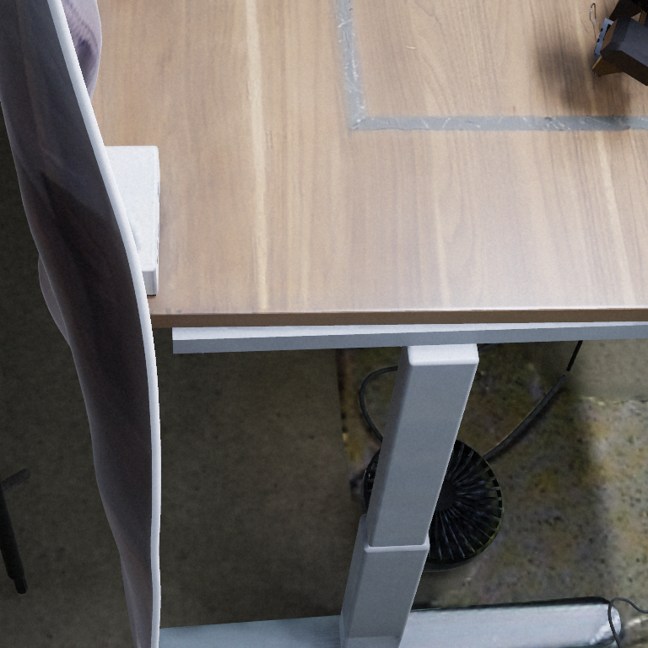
> So how far away from us is pixel (401, 51) in this picture in centimeters?
160 cm
> Pixel (139, 148) closer than 300 cm to the lens? Answer yes or no.
yes
> Does the camera see pixel (87, 471) at a greater distance than pixel (369, 87)? Answer yes or no.
yes
> Estimate the distance from the camera to pixel (579, 439). Answer in centimeters.
236 cm
> What's the range from the camera to pixel (137, 134) in centimeters?
152 cm
> What's the camera's distance to pixel (159, 189) in centimeters?
149 cm
> Find the real distance, not the image one, between pixel (139, 148) and pixel (159, 189). Answer in centimeters.
5 cm
